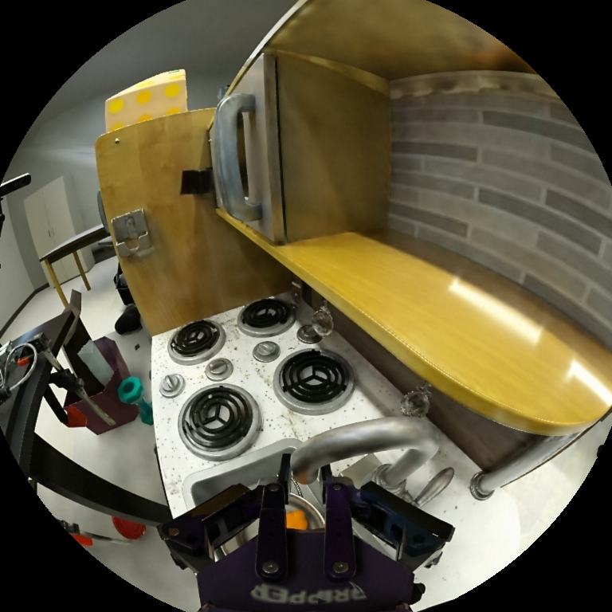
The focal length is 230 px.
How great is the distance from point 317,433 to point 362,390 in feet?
0.336

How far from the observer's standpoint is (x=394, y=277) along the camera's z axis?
127mm

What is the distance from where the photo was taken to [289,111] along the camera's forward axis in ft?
0.407

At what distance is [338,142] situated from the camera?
154 millimetres

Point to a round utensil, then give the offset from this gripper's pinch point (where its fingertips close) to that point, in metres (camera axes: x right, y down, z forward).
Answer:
(417, 406), offset (0.132, 0.000, 0.087)

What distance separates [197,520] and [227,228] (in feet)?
1.548

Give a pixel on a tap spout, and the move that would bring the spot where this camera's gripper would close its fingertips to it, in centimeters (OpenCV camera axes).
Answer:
(396,434), offset (4.6, -5.5, -4.7)

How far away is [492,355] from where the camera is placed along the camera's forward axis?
0.070 metres

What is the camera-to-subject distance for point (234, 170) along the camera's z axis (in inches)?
5.82

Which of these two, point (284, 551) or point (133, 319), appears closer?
point (284, 551)

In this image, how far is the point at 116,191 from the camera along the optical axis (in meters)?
0.278

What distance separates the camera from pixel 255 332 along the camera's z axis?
17.72 inches

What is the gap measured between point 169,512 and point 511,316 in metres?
0.874

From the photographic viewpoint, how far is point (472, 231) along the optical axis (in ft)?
0.474

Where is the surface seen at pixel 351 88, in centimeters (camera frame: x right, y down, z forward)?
(3.9, -18.8, 12.9)

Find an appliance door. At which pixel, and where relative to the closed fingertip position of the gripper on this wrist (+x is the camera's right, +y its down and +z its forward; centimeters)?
[244, 114], offset (-5.5, -29.2, 0.6)

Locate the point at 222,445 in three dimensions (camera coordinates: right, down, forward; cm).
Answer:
(-11.1, 18.6, 24.7)

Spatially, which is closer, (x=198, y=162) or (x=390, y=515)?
(x=390, y=515)

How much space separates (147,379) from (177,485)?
3.545 ft

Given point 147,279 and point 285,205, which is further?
point 147,279

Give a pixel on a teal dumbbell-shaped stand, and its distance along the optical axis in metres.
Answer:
(135, 396), 0.688 metres
